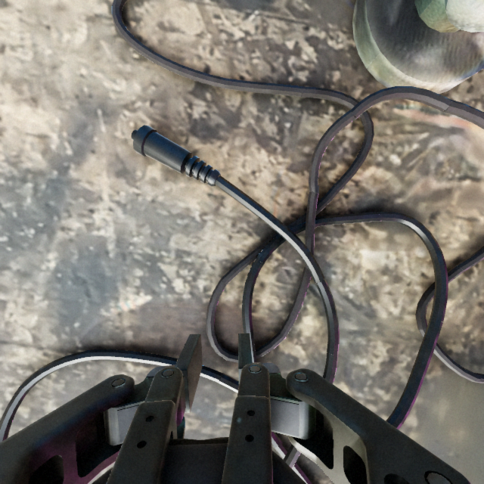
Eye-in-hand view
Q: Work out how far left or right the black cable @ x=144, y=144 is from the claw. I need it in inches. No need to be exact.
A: It's 2 in left.
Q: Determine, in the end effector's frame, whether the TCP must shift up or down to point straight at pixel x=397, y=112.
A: It's up in the gripper's frame.
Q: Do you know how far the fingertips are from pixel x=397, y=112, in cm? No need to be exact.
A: Approximately 23 cm.
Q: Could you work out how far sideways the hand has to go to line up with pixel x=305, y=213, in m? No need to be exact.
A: About 0.06 m right, I think.
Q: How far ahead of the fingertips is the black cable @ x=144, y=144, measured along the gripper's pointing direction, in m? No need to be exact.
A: Something like 0.04 m.
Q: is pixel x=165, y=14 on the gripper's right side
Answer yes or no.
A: no
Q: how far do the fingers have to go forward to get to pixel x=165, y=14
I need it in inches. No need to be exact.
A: Estimated 3 in.
